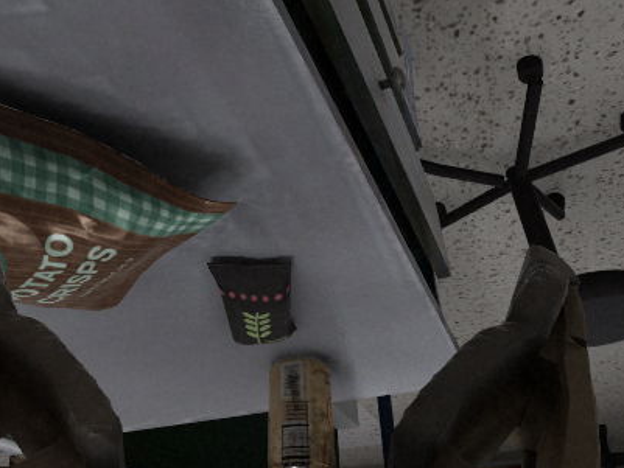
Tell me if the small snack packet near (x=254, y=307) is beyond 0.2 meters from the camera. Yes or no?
yes
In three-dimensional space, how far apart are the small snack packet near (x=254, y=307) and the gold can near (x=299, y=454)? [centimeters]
Looks like 16.1 centimeters.
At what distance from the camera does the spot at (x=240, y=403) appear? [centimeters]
Its depth is about 72.3 centimeters.
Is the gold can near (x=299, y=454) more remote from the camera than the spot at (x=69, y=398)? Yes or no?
yes
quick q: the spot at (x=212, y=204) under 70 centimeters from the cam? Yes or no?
yes
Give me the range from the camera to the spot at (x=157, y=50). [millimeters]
Roughly 270 millimeters.
